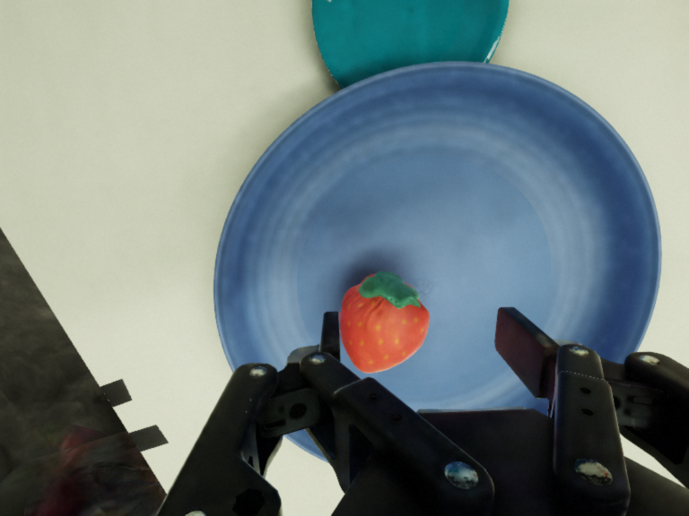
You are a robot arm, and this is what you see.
**Question:** I want the one farther from the camera, the strawberry plush toy located at (390, 332) or the surface at (101, 194). Answer in JSON.
**Answer:** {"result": "surface at (101, 194)"}

**Question:** The surface at (423, 321) closer than the surface at (614, 458)? Answer in JSON.
**Answer:** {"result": false}

**Question:** How far does the strawberry plush toy located at (390, 332) sit from the surface at (174, 42), in cm? Answer in JSON.
**Answer:** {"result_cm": 19.4}

**Question:** how far between the surface at (326, 157) and the surface at (423, 321)
In cm, please. Answer in JSON.
**Answer:** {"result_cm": 10.6}

**Question:** the camera and the surface at (241, 146) more than 44cm apart? Answer in JSON.
**Answer:** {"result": false}

**Question:** I'd like the distance from the camera to the surface at (371, 117). In cm, please. Answer in JSON.
**Answer:** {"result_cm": 19.2}

